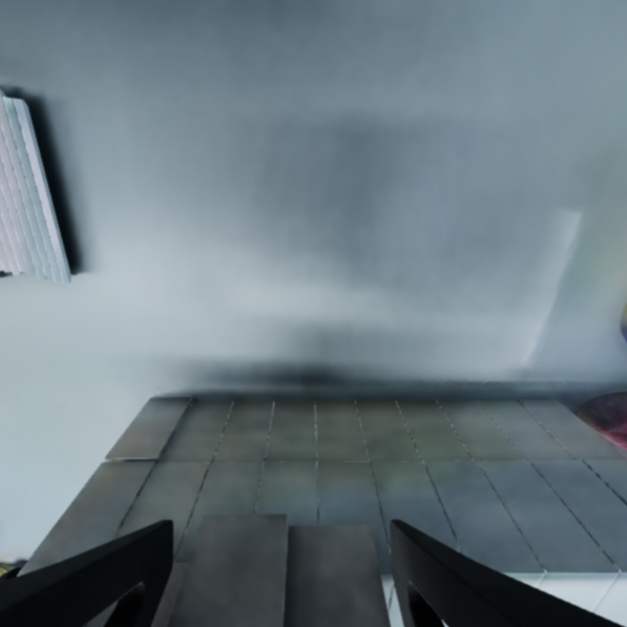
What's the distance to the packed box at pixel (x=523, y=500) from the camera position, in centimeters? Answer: That's 14.0 centimeters.
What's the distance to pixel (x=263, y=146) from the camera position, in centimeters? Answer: That's 14.9 centimeters.
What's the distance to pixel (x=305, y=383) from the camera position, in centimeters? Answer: That's 20.1 centimeters.
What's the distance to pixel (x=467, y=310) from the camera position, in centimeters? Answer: That's 18.5 centimeters.
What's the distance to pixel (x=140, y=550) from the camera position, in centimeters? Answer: That's 6.6 centimeters.
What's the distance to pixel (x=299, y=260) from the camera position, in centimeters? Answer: That's 17.1 centimeters.
